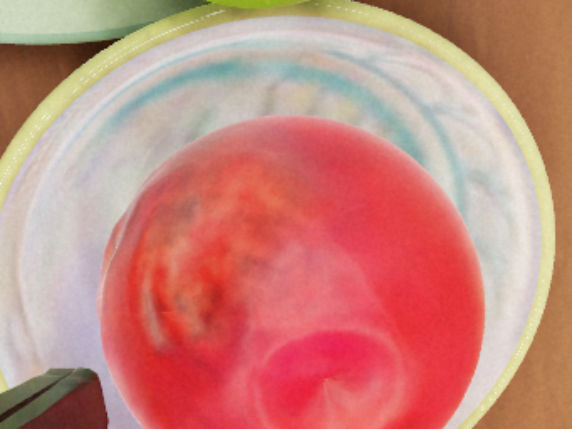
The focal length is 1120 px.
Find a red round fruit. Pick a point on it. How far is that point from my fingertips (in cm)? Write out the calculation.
Where the fingertips would meet: pixel (397, 373), depth ~ 14.4 cm
Red round fruit: pixel (322, 285), depth ~ 19.4 cm
Ahead = object depth - fingertip depth = 19.4 - 14.4 = 5.0 cm
Right of the fingertips ~ -1.4 cm
Down from the fingertips ~ -1.3 cm
Total distance = sqrt(ahead**2 + right**2 + down**2) = sqrt(5.0**2 + (-1.4)**2 + (-1.3)**2) = 5.4 cm
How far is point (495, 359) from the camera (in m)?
0.257
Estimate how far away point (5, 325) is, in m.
0.218
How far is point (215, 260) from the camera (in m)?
0.195
